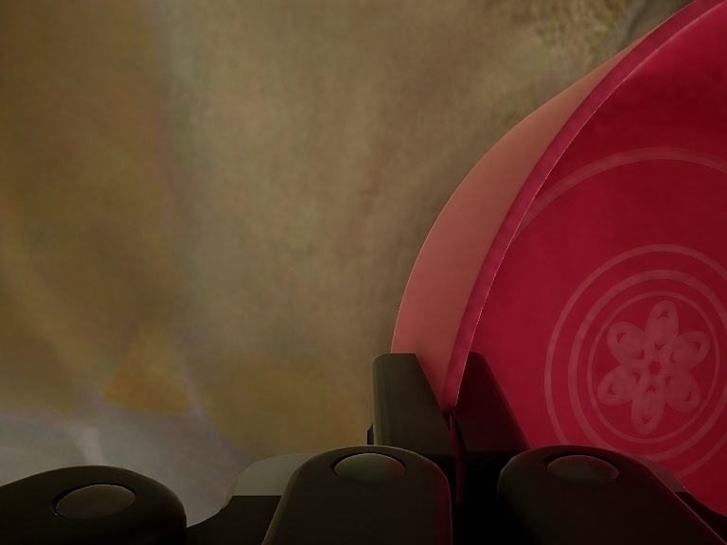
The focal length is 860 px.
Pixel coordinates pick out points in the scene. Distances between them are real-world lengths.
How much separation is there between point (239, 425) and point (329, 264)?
1.68 inches

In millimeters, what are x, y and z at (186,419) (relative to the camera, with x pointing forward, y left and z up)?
(179, 37, -31)

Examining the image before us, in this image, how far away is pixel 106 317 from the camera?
0.17 m

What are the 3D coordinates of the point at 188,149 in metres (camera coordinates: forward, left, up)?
(0.152, 0.031, 0.022)

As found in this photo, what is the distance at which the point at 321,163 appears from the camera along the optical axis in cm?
15.2

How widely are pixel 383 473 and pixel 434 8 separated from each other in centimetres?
11.0

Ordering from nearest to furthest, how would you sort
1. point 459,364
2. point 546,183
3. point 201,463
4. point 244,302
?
point 459,364, point 546,183, point 244,302, point 201,463

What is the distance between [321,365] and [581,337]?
0.05 metres

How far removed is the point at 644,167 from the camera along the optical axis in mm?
141

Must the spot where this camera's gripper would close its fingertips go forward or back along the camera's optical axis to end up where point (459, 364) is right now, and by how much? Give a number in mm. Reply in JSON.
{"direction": "back", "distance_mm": 26}

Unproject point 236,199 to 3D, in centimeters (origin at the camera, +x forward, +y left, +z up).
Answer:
(15.4, 2.3, 1.3)

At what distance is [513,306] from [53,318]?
3.66 inches

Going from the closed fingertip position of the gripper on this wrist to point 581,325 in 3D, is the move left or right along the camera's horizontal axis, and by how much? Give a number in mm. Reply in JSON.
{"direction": "right", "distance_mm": 28}

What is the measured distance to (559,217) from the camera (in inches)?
5.41

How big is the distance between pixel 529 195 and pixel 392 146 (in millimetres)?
75

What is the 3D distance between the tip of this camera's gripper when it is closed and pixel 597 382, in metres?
0.05

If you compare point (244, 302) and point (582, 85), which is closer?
point (582, 85)

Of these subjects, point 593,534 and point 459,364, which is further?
point 459,364

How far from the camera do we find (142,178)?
0.509 ft

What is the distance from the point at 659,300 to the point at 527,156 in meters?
0.07

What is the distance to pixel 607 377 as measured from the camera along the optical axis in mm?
144

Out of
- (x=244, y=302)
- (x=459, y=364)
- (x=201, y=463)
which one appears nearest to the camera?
(x=459, y=364)

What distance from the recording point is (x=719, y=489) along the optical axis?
15.4 cm

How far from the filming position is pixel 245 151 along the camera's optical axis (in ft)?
0.50

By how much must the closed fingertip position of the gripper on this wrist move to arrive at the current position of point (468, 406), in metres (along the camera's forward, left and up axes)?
(-0.025, -0.002, 0.007)

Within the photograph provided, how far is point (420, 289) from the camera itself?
112 millimetres

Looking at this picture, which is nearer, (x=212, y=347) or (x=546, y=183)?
(x=546, y=183)
